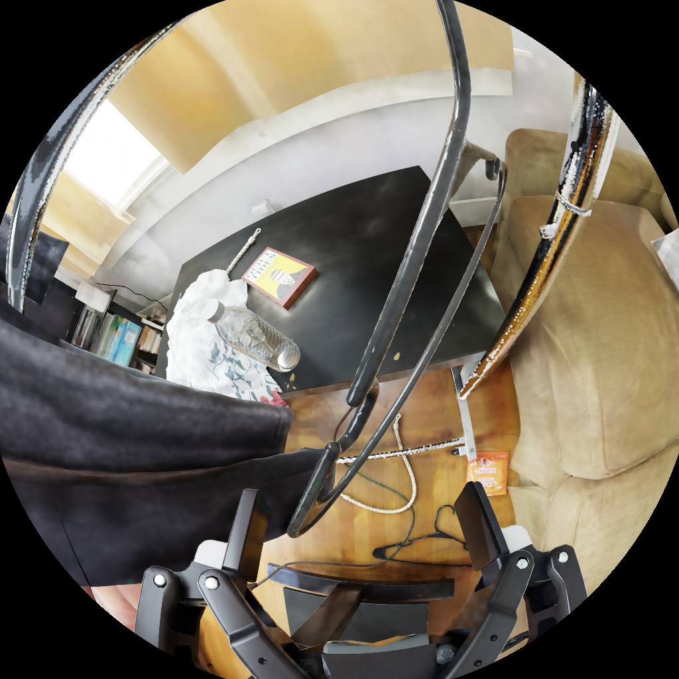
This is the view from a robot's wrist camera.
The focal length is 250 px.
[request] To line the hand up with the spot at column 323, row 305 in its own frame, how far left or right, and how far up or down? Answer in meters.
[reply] To line the gripper up with the spot at column 323, row 305 in its own frame, it should move 0.041 m to the left and 0.028 m down.
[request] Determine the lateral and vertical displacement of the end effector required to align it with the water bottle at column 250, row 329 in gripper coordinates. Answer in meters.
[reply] The gripper should go 0.130 m to the left and 0.014 m down.
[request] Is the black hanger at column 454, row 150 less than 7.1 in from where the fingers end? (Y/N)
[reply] Y
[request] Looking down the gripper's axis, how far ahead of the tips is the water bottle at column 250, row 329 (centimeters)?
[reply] 22.8 cm forward.
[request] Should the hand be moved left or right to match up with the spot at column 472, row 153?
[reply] I'm going with right.
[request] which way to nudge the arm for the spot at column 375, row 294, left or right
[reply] Right!
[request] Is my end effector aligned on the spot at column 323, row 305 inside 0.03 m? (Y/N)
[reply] N
